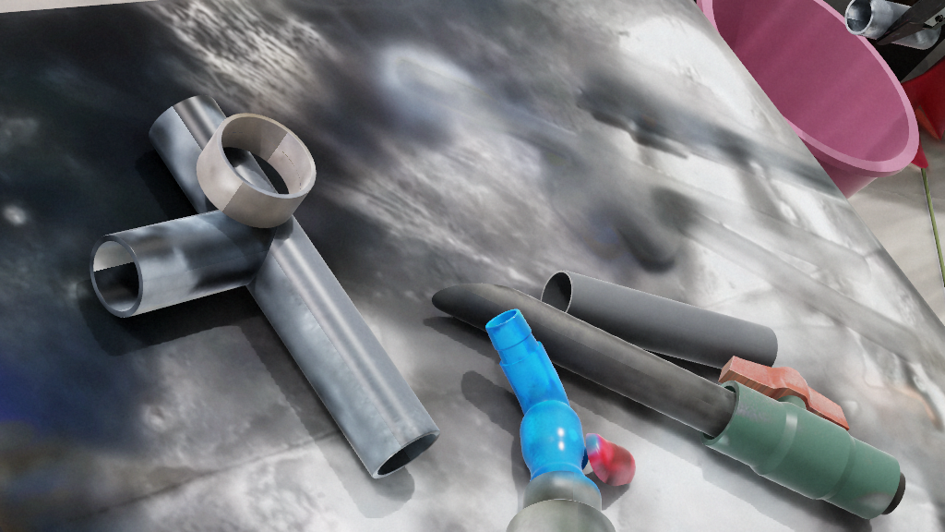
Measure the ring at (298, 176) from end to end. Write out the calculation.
True size: about 4.3 cm
Endpoints: (210, 140), (301, 201)
Size in the image = sqrt((301 - 210)^2 + (201 - 140)^2) = 110 px
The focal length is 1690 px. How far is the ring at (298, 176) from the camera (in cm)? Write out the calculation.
Depth = focal length * true size / size in the image = 1690 * 4.3 / 110 = 66.1 cm
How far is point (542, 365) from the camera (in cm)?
72.1
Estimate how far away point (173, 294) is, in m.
0.642
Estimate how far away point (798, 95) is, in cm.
127.7
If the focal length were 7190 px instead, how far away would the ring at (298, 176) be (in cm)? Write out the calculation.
Depth = focal length * true size / size in the image = 7190 * 4.3 / 110 = 281.1 cm
